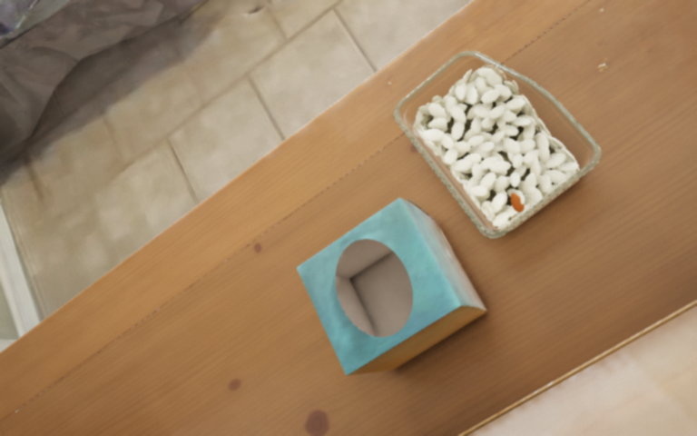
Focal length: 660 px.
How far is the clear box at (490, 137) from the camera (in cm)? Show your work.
Physical size ~ 12.6 cm
Edge pixels: (439, 177), (549, 93)
Size in the image = sqrt((549 - 439)**2 + (177 - 93)**2) = 138 px
Depth = focal length * physical size / size in the image = 660 * 12.6 / 138 = 60.3 cm
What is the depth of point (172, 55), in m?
2.04
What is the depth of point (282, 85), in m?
1.87
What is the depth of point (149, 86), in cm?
205.0
